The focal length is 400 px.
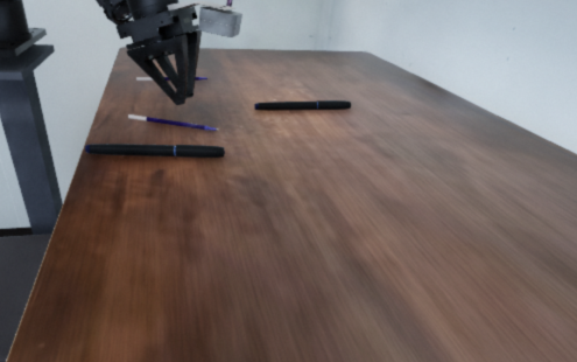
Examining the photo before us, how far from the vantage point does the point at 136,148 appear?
1.379 ft

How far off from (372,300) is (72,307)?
0.642 ft

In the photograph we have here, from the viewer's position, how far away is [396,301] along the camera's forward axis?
27.7 cm

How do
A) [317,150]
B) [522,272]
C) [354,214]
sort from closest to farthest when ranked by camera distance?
1. [522,272]
2. [354,214]
3. [317,150]

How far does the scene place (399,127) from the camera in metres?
0.585

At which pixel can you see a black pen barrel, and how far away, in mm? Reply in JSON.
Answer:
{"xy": [269, 105], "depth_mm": 592}

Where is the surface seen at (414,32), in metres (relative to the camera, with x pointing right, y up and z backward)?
(0.258, 0.308, -0.889)

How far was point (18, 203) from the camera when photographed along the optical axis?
4.294 ft

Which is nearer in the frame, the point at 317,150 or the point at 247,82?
the point at 317,150

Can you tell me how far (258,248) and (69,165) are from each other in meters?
1.228

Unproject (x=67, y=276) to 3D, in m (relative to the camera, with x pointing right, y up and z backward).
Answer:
(-0.152, -0.065, -0.258)

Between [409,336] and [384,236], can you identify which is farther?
[384,236]

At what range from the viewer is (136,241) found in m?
0.300

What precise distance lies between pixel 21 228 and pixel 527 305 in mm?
1550

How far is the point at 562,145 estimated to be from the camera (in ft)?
1.905

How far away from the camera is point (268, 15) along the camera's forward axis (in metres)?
1.263

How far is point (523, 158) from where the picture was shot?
0.529 meters

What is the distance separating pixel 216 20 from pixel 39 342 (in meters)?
0.355
